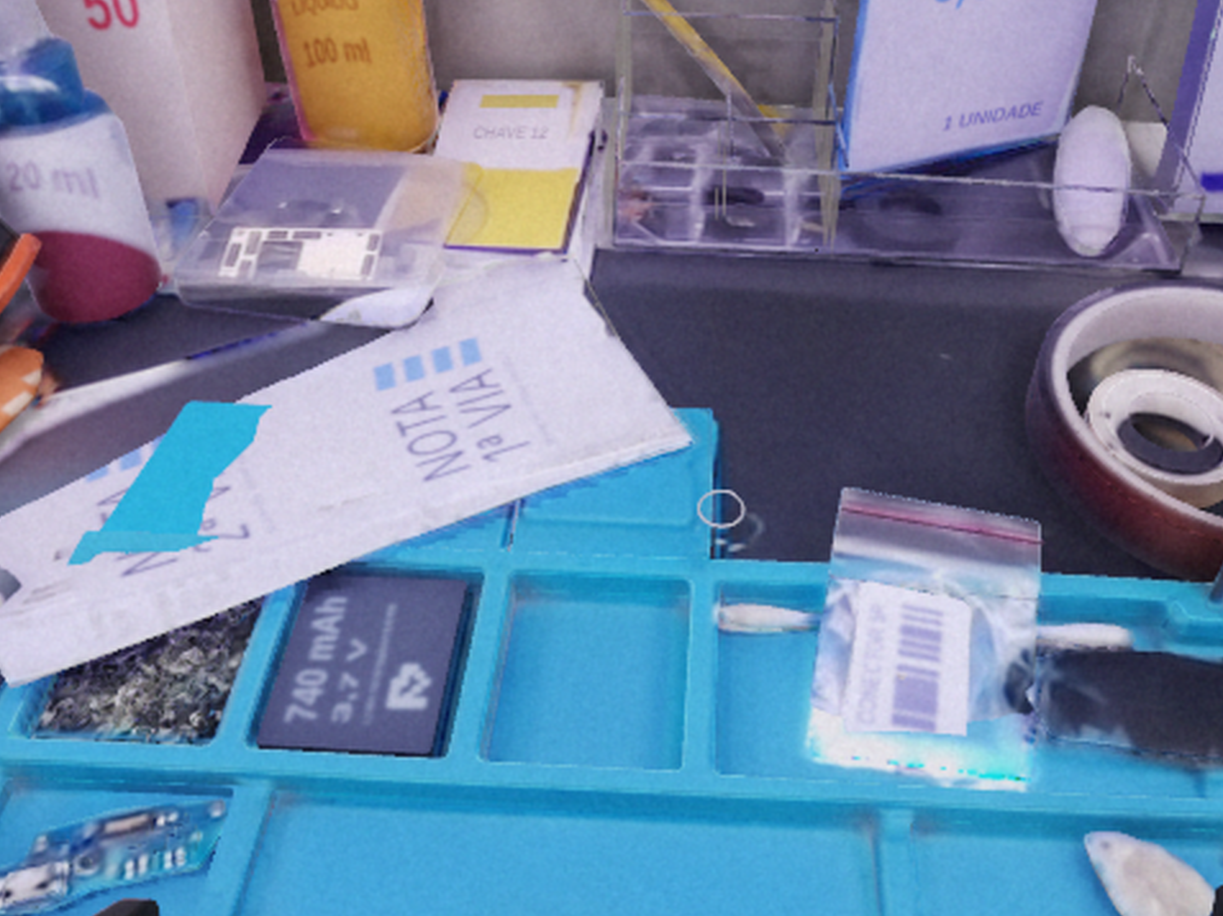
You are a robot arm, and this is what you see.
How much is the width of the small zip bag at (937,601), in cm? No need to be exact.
~4 centimetres

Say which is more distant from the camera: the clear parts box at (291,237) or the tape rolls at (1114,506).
The clear parts box

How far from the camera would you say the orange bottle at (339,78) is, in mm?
~345 millimetres

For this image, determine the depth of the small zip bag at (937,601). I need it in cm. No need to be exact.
~24 centimetres

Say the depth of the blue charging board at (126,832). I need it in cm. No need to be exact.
~20 centimetres

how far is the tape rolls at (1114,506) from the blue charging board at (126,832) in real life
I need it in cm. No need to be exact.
~20 centimetres

